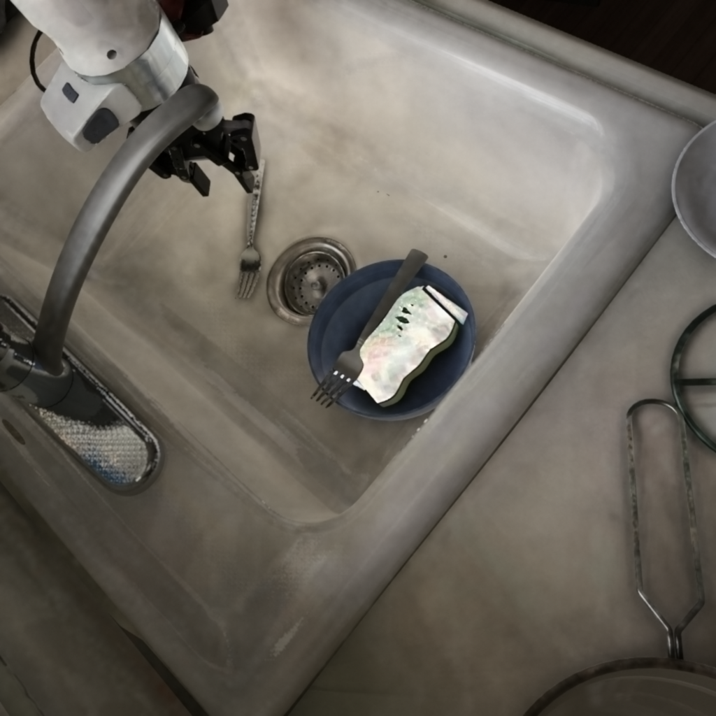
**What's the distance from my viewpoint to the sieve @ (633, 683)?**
Approx. 36 centimetres

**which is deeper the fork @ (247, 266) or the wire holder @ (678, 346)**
The fork

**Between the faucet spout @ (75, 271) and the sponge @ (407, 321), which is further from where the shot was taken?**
The sponge

